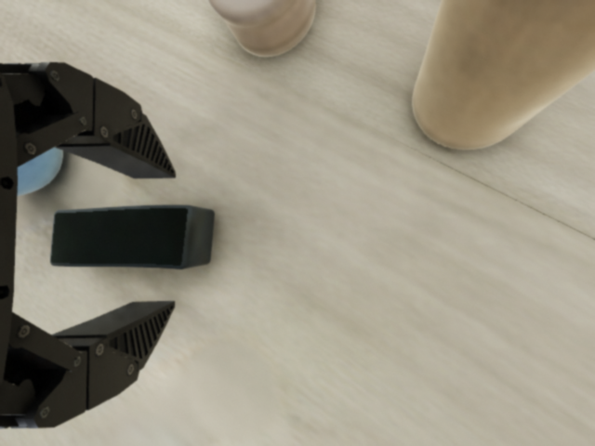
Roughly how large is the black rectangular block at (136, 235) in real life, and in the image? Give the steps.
Physical size ≈ 12.0 cm
Endpoints: (52, 233), (212, 237)
Size in pixels = √((212 - 52)² + (237 - 233)²) = 160 px
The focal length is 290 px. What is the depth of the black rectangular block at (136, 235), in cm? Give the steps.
Depth = focal length · physical size / size in pixels = 290 · 12.0 / 160 = 21.8 cm
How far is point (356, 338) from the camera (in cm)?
18.7
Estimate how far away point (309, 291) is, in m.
0.196
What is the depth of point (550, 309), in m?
0.161
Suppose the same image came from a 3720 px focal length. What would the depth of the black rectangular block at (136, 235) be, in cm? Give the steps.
Depth = focal length · physical size / size in pixels = 3720 · 12.0 / 160 = 279.0 cm
